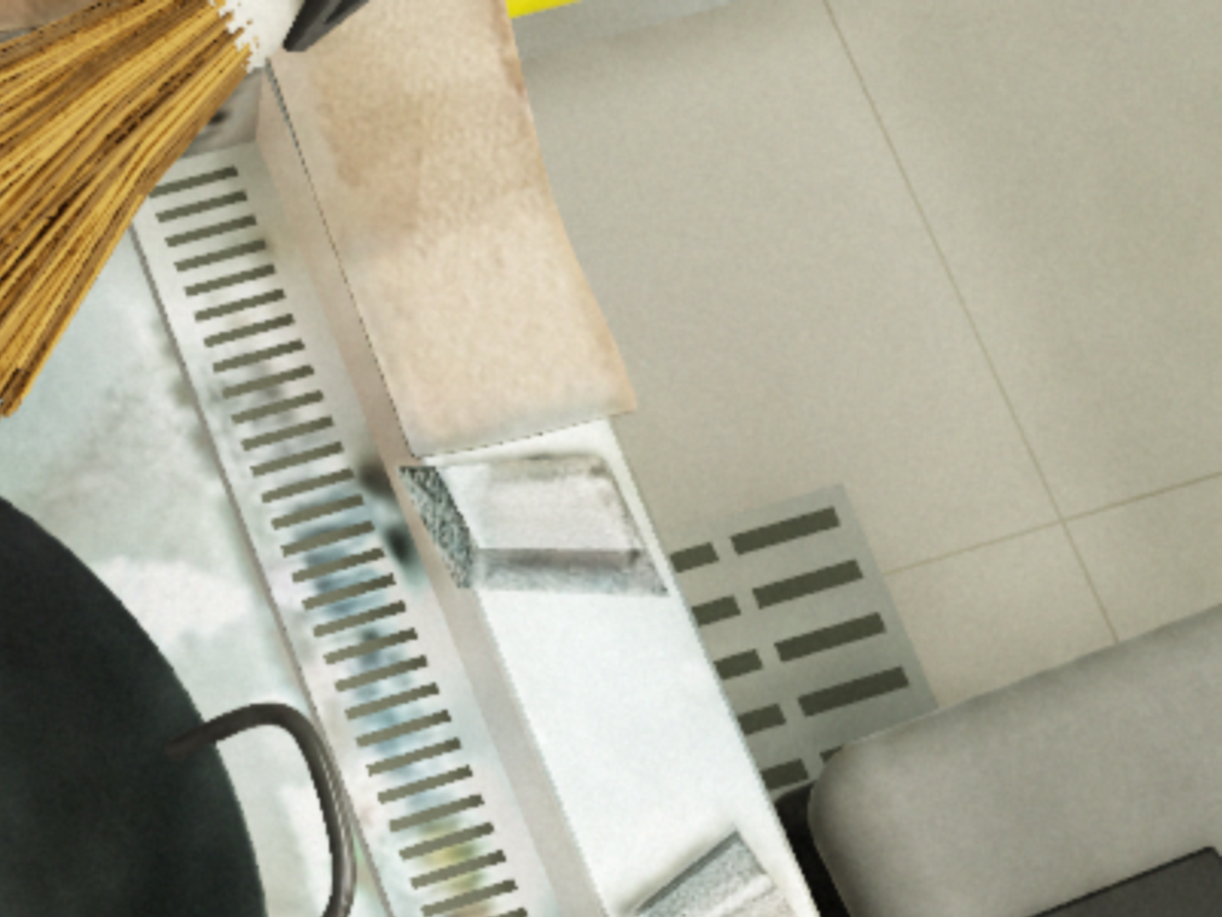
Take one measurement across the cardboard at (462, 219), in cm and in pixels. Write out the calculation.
True size ~ 9.4 cm
Endpoints: (338, 260), (551, 190)
Size in the image = sqrt((551 - 338)**2 + (260 - 190)**2) = 224 px
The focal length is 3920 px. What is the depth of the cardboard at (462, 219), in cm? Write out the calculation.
Depth = focal length * true size / size in the image = 3920 * 9.4 / 224 = 164.5 cm
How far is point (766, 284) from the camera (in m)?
2.51
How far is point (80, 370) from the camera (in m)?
1.61
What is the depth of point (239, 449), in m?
1.60
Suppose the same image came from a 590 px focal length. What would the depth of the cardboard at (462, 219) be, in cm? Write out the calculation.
Depth = focal length * true size / size in the image = 590 * 9.4 / 224 = 24.8 cm
